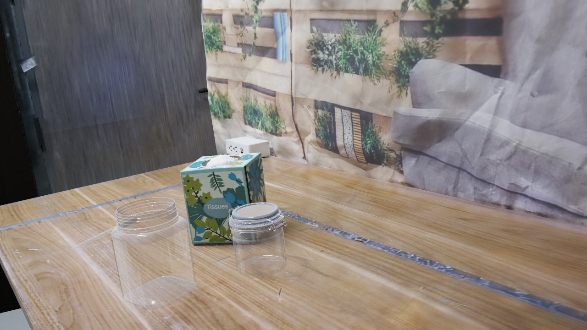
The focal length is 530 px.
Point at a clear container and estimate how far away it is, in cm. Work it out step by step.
Position in the image: (252, 255)
Opposite edges: (256, 202), (262, 276)
Size in the image = √((262 − 256)² + (276 − 202)²) = 74 px
Actual size ≈ 11.2 cm
Depth = focal length × actual size ÷ size in the image = 530 × 11.2 ÷ 74 = 80.2 cm
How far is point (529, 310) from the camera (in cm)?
61.2
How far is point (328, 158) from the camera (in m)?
1.335
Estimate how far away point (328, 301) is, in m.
0.678
